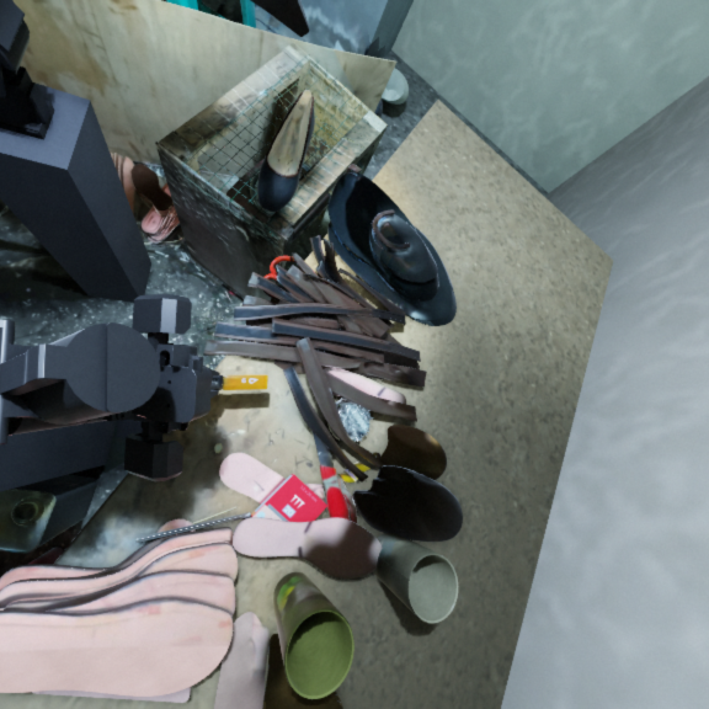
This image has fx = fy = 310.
**gripper aperture needed for the green cup seen at column 326, row 666? Measure in cm.**
About 7.5 cm

**Estimate the camera's range to the leather strips seen at column 347, row 380. Measure in cm.**
About 51.3 cm

**Estimate the distance from the camera to the green cup seen at column 326, row 666. Measure in cm.**
About 33.6 cm

